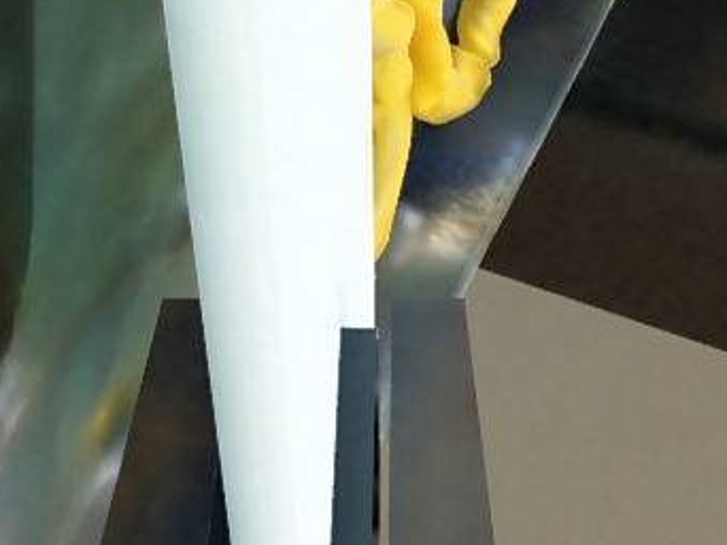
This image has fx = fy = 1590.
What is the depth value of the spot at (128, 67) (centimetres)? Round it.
20 cm
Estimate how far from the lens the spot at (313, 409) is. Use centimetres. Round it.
6 cm
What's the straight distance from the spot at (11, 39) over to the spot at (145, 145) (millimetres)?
38 mm
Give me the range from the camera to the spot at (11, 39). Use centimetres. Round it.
18 cm
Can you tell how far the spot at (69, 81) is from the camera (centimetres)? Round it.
19 cm
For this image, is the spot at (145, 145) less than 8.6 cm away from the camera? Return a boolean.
false
